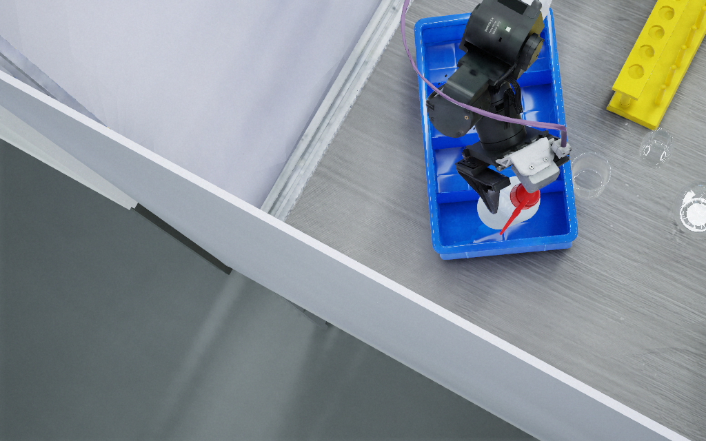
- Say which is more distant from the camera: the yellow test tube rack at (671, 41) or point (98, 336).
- Point (98, 336)
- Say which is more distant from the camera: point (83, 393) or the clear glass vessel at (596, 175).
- Point (83, 393)
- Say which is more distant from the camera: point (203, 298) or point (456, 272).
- Point (203, 298)
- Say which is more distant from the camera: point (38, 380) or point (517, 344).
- Point (38, 380)
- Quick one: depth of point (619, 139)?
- Roughly 1.67 m
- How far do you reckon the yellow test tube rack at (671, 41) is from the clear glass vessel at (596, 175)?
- Roughly 0.23 m
